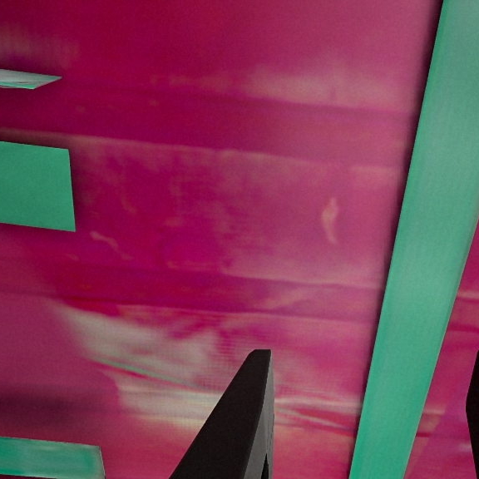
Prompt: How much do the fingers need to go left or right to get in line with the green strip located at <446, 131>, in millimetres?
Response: right by 14mm

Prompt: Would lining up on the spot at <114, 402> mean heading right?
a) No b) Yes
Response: a

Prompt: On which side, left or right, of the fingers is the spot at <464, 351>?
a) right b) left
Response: a

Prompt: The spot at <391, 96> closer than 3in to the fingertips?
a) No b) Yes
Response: b

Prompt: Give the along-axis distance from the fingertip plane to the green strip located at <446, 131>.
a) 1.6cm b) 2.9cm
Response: b

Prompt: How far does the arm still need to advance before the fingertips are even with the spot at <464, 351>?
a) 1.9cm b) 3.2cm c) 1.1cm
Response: b

